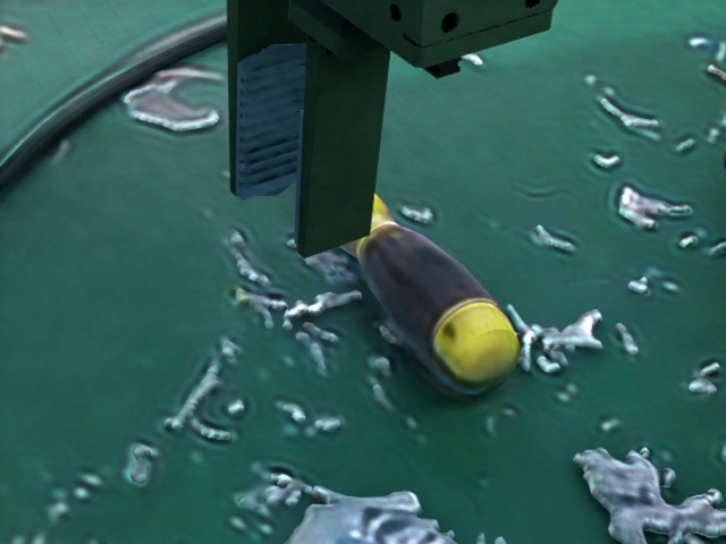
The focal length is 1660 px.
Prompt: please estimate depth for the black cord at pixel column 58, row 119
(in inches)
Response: 23.9 in

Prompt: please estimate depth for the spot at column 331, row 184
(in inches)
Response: 18.7 in

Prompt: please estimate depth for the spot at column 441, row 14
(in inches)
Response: 15.2 in

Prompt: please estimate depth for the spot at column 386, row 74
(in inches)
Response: 18.2 in

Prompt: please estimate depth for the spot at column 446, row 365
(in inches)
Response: 19.3 in

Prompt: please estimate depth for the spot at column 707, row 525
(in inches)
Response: 17.9 in

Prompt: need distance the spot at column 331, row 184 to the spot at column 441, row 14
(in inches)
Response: 3.9 in

